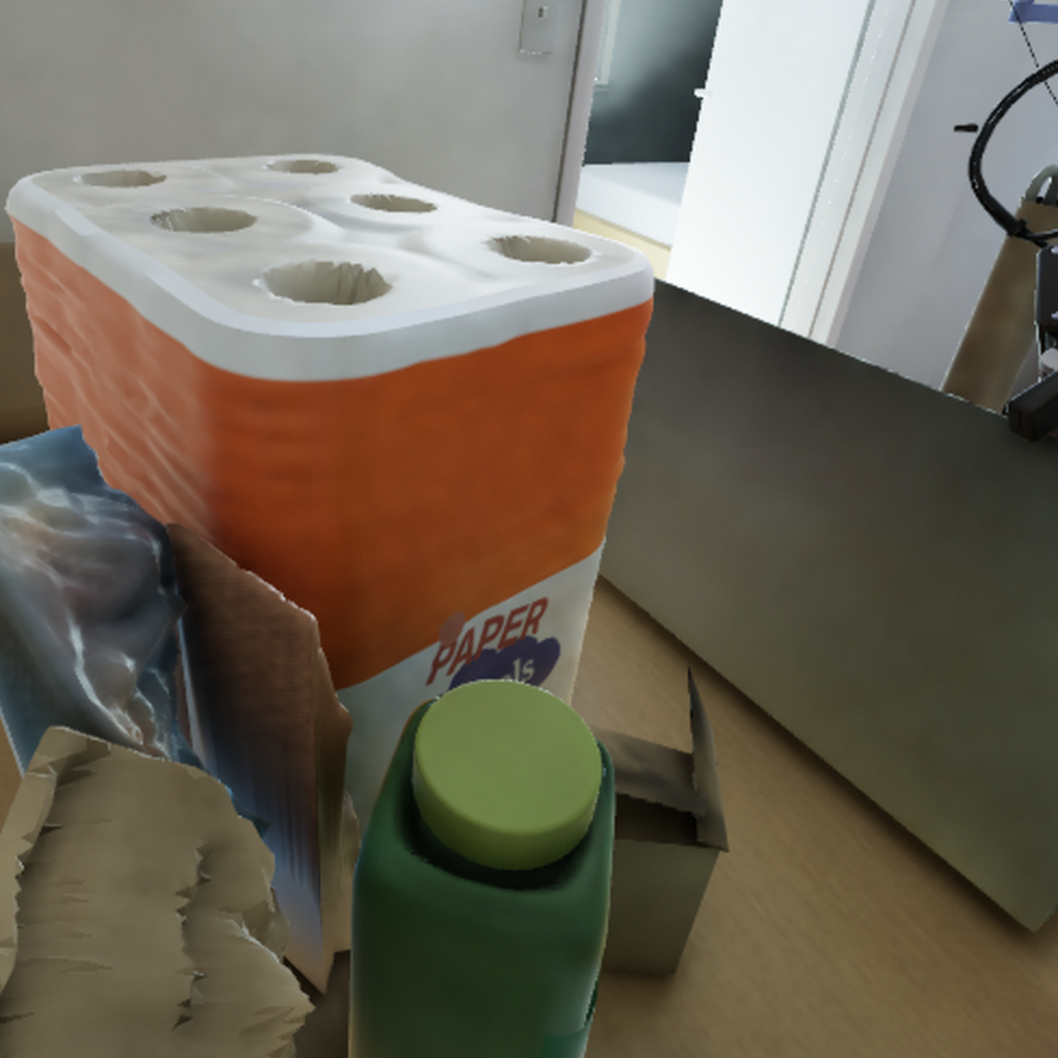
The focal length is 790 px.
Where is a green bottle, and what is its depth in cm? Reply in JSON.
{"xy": [535, 857], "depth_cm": 22.1}
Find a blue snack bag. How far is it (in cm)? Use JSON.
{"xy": [65, 563], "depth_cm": 24.8}
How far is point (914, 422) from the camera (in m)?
0.412
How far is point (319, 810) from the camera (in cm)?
27.9
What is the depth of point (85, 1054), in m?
0.146
